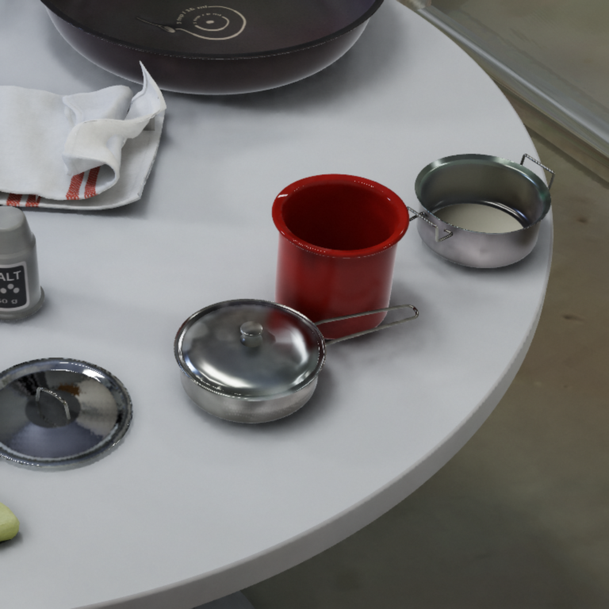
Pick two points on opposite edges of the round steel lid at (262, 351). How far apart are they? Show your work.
Physical span ≈ 9.6 cm
Opposite edges: (175, 346), (324, 355)
Span in pixels = √((324 - 175)² + (355 - 346)²) = 149 px
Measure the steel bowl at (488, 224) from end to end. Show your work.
Physical span ≈ 10.3 cm
Opposite edges: (410, 210), (548, 210)
Span in pixels = 548 - 410 = 138 px
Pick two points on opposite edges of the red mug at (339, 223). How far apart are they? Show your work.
Physical span ≈ 10.1 cm
Opposite edges: (338, 173), (343, 315)
Span in pixels = √((343 - 338)² + (315 - 173)²) = 142 px
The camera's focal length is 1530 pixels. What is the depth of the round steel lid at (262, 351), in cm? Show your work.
Distance from the camera = focal length · physical span / span in pixels = 1530 · 9.6 / 149 = 98.6 cm
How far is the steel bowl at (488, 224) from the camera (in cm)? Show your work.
Distance from the camera = focal length · physical span / span in pixels = 1530 · 10.3 / 138 = 114.2 cm
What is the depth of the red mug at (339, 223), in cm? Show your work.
Distance from the camera = focal length · physical span / span in pixels = 1530 · 10.1 / 142 = 108.8 cm
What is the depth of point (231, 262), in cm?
110.0
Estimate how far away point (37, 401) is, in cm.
97.1
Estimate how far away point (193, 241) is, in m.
1.117
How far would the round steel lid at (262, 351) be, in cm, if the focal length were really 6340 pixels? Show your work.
Distance from the camera = focal length · physical span / span in pixels = 6340 · 9.6 / 149 = 408.5 cm
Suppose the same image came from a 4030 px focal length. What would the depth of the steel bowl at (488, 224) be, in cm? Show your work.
Distance from the camera = focal length · physical span / span in pixels = 4030 · 10.3 / 138 = 300.8 cm
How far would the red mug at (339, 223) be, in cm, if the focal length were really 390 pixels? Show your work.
Distance from the camera = focal length · physical span / span in pixels = 390 · 10.1 / 142 = 27.7 cm
